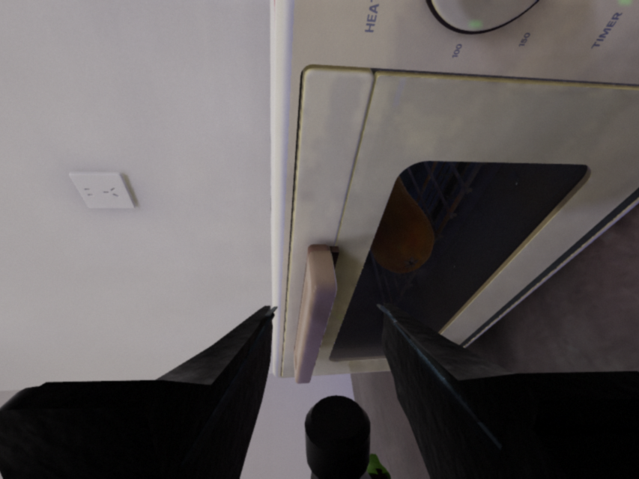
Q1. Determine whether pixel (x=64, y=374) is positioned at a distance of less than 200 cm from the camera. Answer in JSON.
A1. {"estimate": true}

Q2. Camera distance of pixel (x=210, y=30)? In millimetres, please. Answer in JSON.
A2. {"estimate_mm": 427}

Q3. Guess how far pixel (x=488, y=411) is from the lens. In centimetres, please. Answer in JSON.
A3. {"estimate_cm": 6.7}

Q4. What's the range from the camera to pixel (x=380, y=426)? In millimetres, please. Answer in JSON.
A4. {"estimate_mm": 634}

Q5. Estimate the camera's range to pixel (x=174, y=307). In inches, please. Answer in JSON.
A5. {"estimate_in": 37.3}

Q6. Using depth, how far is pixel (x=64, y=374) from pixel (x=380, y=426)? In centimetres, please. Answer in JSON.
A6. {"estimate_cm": 126.8}

